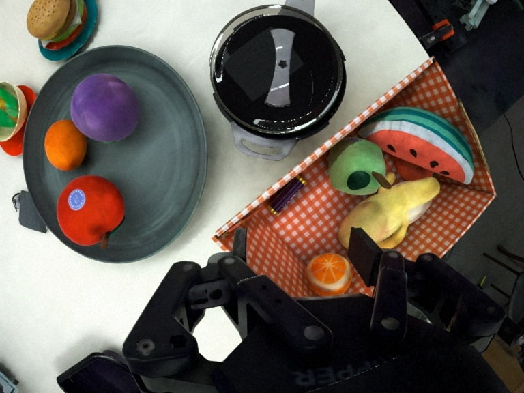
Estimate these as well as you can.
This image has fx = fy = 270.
Q1. Break down the path from the hand to the purple round toy seen at x=105, y=97 into its three gripper-frame parts. Report lengths in inches.
A1. left by 6.2 / up by 4.0 / forward by 2.6

Q2. Could you say whether the halved orange toy seen at x=336, y=273 or the toy food seen at x=418, y=142 is closer to the end effector tips?
A2. halved orange toy

Q3. gripper to the green toy food seen at x=361, y=171 move?? left right up down fwd back
Report lengths in inches.
A3. right by 2.6 / up by 1.2 / forward by 2.4

Q4. With depth held fixed, what translation aligns the gripper with the toy burger top bun in inches?
A4. left by 10.3 / up by 8.3

Q5. How far is the fingertip position from pixel x=426, y=106 in inches? Just the number.
A5. 8.3

